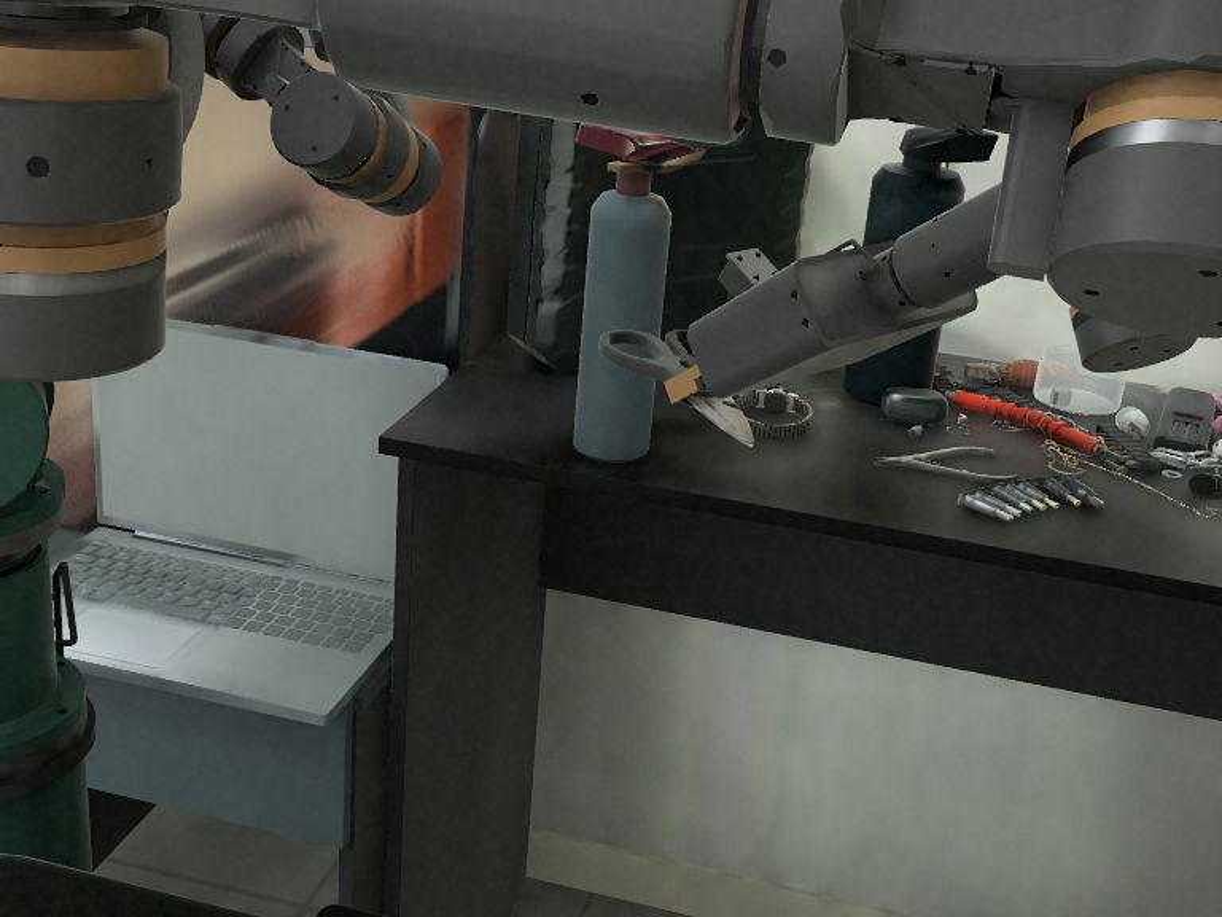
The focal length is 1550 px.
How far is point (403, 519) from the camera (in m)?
1.29
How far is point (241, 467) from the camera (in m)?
1.49
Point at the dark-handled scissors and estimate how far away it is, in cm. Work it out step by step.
Position in the image: (664, 362)
Edge pixels: (603, 355), (690, 355)
Apparent size = 690 - 603 = 87 px
Physical size ~ 5.6 cm
Depth = focal length * physical size / apparent size = 1550 * 5.6 / 87 = 99.8 cm
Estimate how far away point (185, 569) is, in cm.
149.2
